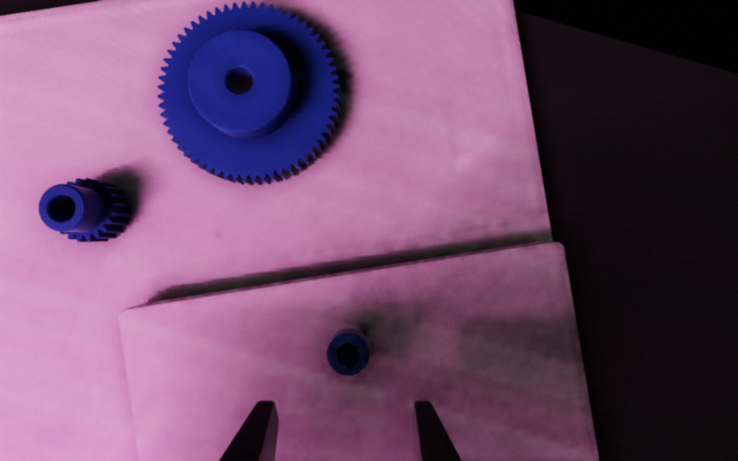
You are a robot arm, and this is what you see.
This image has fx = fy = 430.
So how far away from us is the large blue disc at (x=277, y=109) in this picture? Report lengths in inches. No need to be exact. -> Looks like 5 in.
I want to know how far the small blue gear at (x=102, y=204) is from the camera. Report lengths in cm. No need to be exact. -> Looks like 14 cm.
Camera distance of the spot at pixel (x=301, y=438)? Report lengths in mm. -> About 141 mm.
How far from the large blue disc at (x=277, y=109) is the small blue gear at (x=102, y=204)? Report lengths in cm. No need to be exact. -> Looks like 7 cm.
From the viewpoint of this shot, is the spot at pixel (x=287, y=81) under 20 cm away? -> yes
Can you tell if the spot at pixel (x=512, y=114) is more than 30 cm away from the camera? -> no
